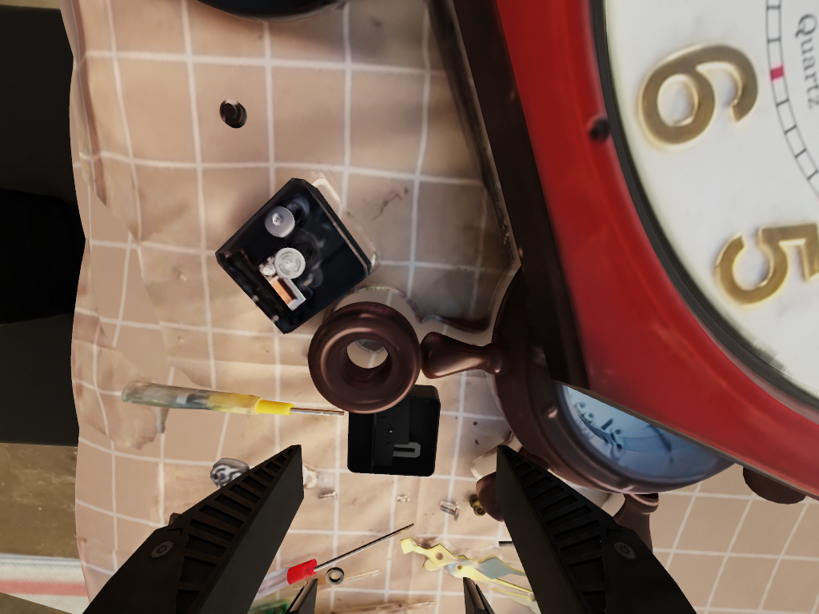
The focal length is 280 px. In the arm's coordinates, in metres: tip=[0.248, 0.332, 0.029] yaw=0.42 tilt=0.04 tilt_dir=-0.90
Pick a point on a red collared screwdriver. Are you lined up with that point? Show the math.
Red collared screwdriver: pixel (287, 574)
Spot straight below the gripper: (401, 415)
Offset right in the picture ≈ -0.080 m
Offset up in the picture ≈ -0.123 m
Picture right, in the arm's axes = (cos(yaw), sin(yaw)) = (cos(0.42), sin(0.42)) = (0.913, 0.408)
Picture up, in the arm's axes = (-sin(yaw), cos(yaw)) = (-0.408, 0.913)
Move = offset right × picture right + offset up × picture up = -0.080 × (0.913, 0.408) + (-0.123) × (-0.408, 0.913) = (-0.023, -0.145) m
Goal = tip + move = (0.248, 0.332) + (-0.023, -0.145) = (0.225, 0.187) m
Distance to move = √((-0.023)² + (-0.145)²) = 0.147 m
Lined up (within 0.02 m)? 0.147 ≥ 0.02, so no
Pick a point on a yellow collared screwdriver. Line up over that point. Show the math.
Yellow collared screwdriver: pixel (159, 399)
Spot straight below the gripper: (401, 415)
Offset right in the picture ≈ -0.148 m
Offset up in the picture ≈ 0.012 m
Picture right, in the arm's axes = (cos(yaw), sin(yaw)) = (cos(0.42), sin(0.42)) = (0.913, 0.408)
Picture up, in the arm's axes = (-sin(yaw), cos(yaw)) = (-0.408, 0.913)
Move = offset right × picture right + offset up × picture up = -0.148 × (0.913, 0.408) + 0.012 × (-0.408, 0.913) = (-0.140, -0.049) m
Goal = tip + move = (0.248, 0.332) + (-0.140, -0.049) = (0.108, 0.283) m
Distance to move = √((-0.140)² + (-0.049)²) = 0.148 m
Lined up before the move (within 0.02 m)? 0.148 ≥ 0.02, so no
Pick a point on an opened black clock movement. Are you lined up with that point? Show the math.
Opened black clock movement: pixel (301, 258)
Spot straight below the gripper: (401, 415)
Offset right in the picture ≈ -0.052 m
Offset up in the picture ≈ 0.098 m
Picture right, in the arm's axes = (cos(yaw), sin(yaw)) = (cos(0.42), sin(0.42)) = (0.913, 0.408)
Picture up, in the arm's axes = (-sin(yaw), cos(yaw)) = (-0.408, 0.913)
Move = offset right × picture right + offset up × picture up = -0.052 × (0.913, 0.408) + 0.098 × (-0.408, 0.913) = (-0.087, 0.068) m
Goal = tip + move = (0.248, 0.332) + (-0.087, 0.068) = (0.161, 0.400) m
Distance to move = √((-0.087)² + 0.068²) = 0.110 m
Lined up (within 0.02 m)? 0.110 ≥ 0.02, so no
